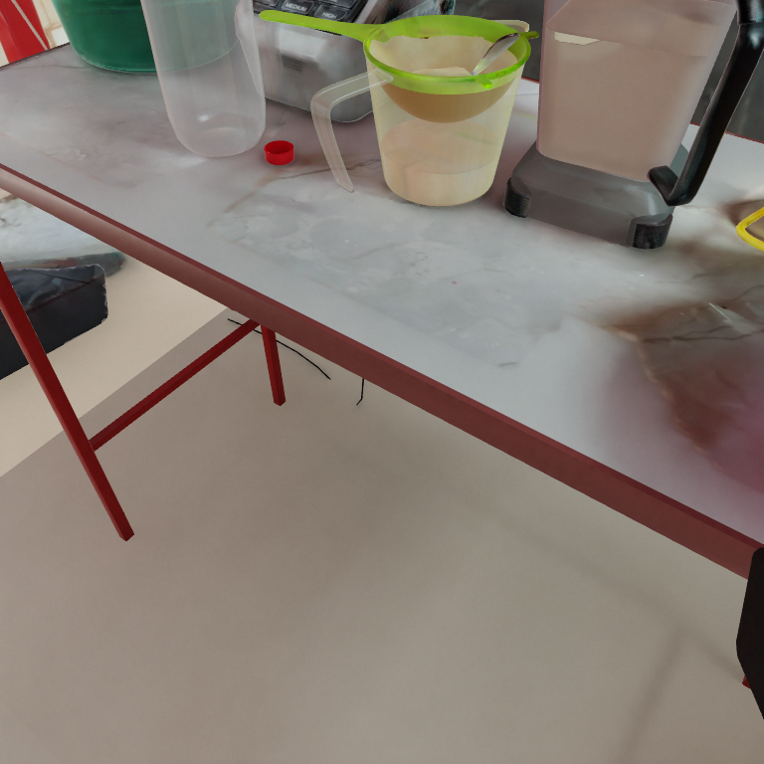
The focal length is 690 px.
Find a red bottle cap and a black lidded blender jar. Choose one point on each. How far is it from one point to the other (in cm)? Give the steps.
Red bottle cap: at (279, 149), depth ≈ 72.7 cm
Black lidded blender jar: at (643, 107), depth ≈ 53.7 cm
Difference across the image ≈ 31.4 cm
Depth difference = 72.7 − 53.7 = 19.0 cm
Distance = √(difference across the image² + depth difference²) = √(31.4² + 19.0²) = 36.7 cm
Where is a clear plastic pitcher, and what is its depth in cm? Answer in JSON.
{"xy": [433, 129], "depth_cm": 58.4}
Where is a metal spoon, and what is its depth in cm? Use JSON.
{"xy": [504, 41], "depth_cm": 49.1}
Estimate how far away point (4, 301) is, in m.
1.003
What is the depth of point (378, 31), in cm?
62.0
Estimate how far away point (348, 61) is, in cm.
71.2
